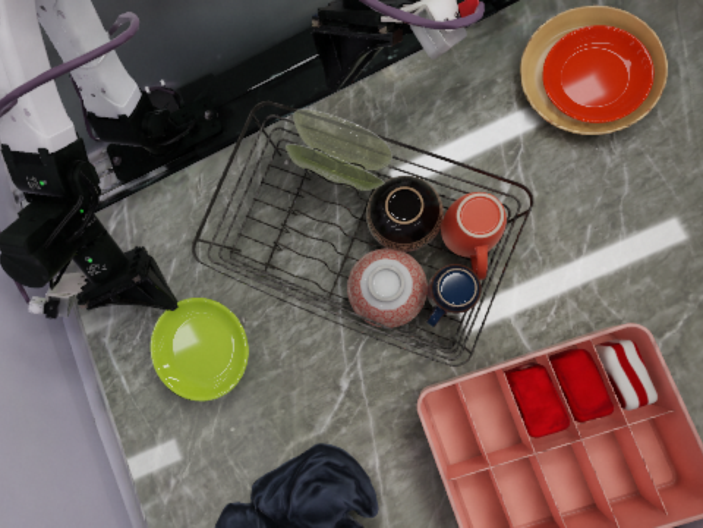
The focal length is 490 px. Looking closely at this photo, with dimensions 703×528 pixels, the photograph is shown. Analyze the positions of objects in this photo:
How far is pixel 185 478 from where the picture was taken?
744 mm

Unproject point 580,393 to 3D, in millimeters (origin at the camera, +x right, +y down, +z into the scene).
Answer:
(294, 167, 653)

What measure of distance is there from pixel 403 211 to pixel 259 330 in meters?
0.29

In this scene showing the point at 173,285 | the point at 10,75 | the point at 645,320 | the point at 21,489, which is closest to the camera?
the point at 10,75

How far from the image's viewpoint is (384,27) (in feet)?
1.58

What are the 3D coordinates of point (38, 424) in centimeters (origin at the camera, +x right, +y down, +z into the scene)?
(-45.4, 23.3, 68.4)

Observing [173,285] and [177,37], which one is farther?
[177,37]

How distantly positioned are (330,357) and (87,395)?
17.02 inches

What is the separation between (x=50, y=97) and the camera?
518mm

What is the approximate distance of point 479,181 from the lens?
0.76 metres

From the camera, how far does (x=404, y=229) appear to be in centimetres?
68.3

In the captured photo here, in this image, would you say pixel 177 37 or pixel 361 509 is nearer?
pixel 361 509

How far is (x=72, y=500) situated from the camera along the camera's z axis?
680 mm

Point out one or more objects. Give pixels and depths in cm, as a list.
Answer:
- large yellowish tan plate (626, 21): 75.2 cm
- translucent green plate (336, 140): 64.0 cm
- red plate (589, 81): 75.8 cm
- orange mug (481, 219): 62.7 cm

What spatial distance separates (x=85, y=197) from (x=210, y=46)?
0.41m

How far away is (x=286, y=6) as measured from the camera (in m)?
0.83

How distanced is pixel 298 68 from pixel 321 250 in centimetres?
31.0

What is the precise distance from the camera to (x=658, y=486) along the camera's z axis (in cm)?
68.1
